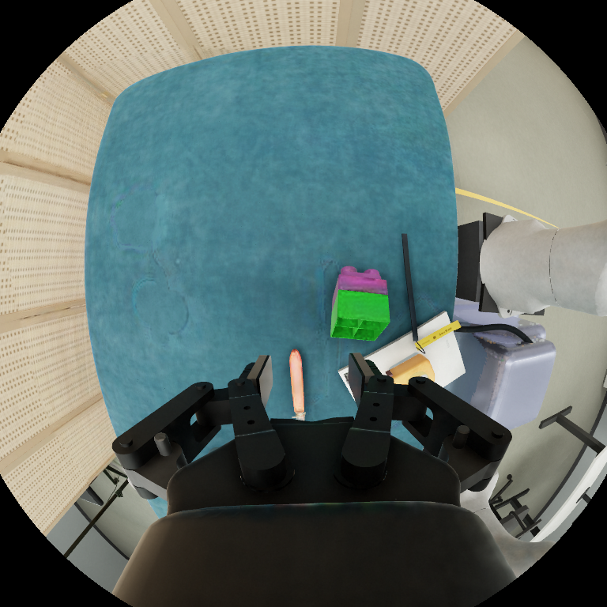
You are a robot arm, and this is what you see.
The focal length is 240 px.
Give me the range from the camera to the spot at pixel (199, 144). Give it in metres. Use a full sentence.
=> The spot at pixel (199, 144) sits 0.313 meters from the camera.
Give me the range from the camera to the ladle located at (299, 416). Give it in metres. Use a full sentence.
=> The ladle located at (299, 416) sits 0.334 meters from the camera.
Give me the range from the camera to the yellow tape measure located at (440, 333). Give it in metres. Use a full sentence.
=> The yellow tape measure located at (440, 333) sits 0.327 meters from the camera.
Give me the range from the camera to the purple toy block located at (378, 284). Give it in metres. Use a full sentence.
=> The purple toy block located at (378, 284) sits 0.281 meters from the camera.
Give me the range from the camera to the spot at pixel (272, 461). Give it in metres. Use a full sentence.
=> The spot at pixel (272, 461) sits 0.049 meters from the camera.
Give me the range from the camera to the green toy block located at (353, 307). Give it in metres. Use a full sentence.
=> The green toy block located at (353, 307) sits 0.265 meters from the camera.
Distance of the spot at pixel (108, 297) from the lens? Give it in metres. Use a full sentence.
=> The camera depth at the spot at pixel (108, 297) is 0.356 meters.
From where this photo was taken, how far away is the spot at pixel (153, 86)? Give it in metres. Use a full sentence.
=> In this image, the depth of the spot at pixel (153, 86) is roughly 0.290 meters.
